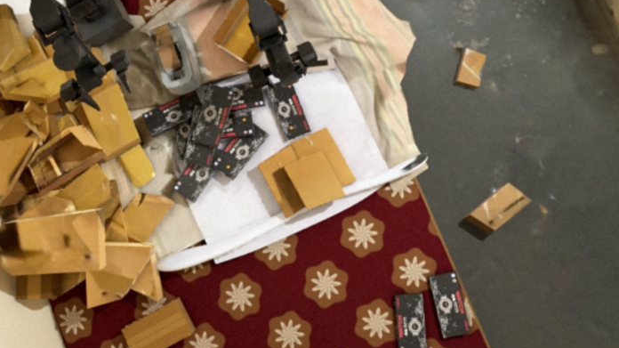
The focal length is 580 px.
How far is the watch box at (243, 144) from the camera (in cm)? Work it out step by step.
Real size ≈ 18.1 cm
Opposite edges: (222, 172), (258, 126)
Size in pixels = √((258 - 222)² + (172 - 126)²) = 58 px
Distance = focal length · real size / size in pixels = 580 · 18.1 / 58 = 181.0 cm
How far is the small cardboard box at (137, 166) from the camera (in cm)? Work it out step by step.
Real size ≈ 11.4 cm
Opposite edges: (127, 151), (147, 181)
Size in pixels = √((147 - 127)² + (181 - 151)²) = 36 px
Distance = focal length · real size / size in pixels = 580 · 11.4 / 36 = 183.7 cm
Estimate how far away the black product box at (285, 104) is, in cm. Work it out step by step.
Real size ≈ 18.1 cm
Opposite edges: (277, 82), (298, 136)
Size in pixels = √((298 - 277)² + (136 - 82)²) = 58 px
Distance = focal length · real size / size in pixels = 580 · 18.1 / 58 = 181.0 cm
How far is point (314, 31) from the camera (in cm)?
177.3
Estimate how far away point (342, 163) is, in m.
1.73
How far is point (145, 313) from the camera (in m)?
1.82
